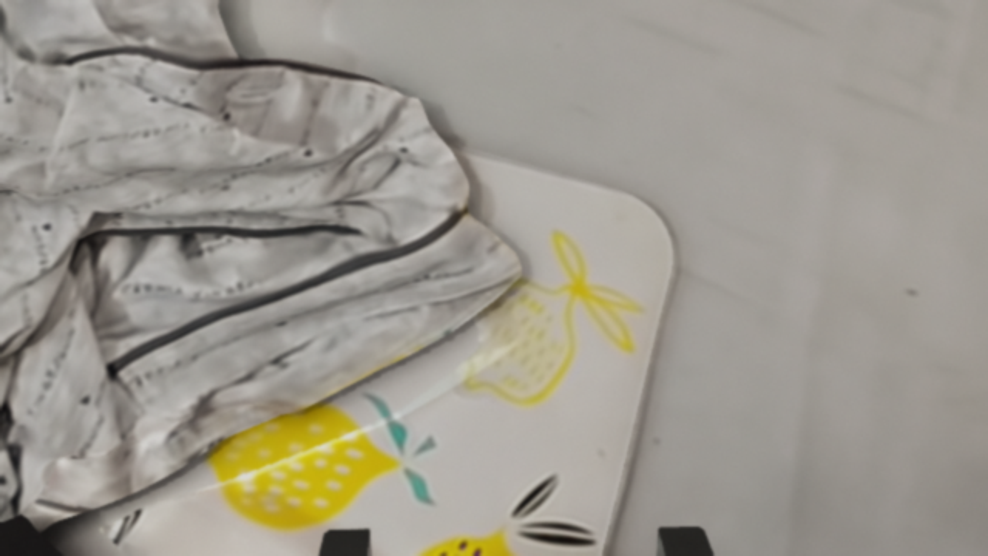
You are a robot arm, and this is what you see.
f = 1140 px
Determine the vertical component, in the gripper camera image, of the point at x=87, y=19's offset from the gripper's pointing line. Answer in cm. 4 cm up
Check the distance from my fingertips to the point at x=970, y=348. Answer in cm. 21 cm
gripper has to go right for the point at x=87, y=19? No
